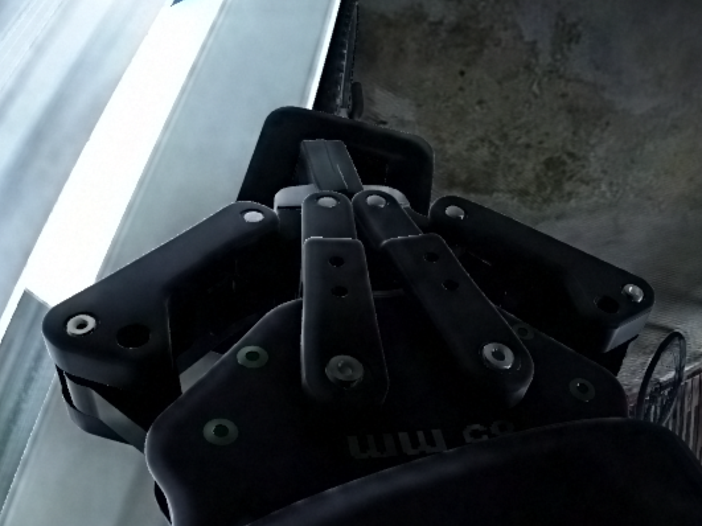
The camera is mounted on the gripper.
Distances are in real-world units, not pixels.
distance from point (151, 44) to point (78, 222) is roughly 15.7 inches
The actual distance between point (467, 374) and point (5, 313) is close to 6.4 inches.
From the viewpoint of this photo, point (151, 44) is 37.4 inches away.
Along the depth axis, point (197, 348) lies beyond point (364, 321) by 1.0 inches.
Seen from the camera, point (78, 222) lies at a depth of 33.1 inches.
